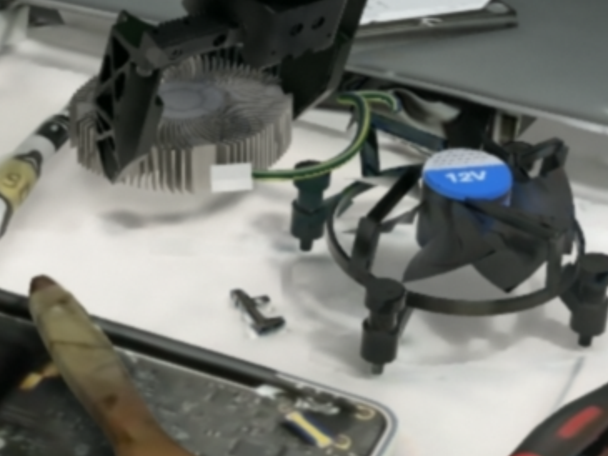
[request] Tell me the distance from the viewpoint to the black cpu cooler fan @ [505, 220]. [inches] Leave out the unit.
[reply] 31.1
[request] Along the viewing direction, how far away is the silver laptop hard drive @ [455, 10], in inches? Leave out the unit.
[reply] 37.2
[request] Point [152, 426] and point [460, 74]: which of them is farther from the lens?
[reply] point [460, 74]
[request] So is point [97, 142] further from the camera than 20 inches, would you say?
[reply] Yes
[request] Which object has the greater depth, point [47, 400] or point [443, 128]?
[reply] point [443, 128]
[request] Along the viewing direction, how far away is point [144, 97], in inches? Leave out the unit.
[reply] 31.6
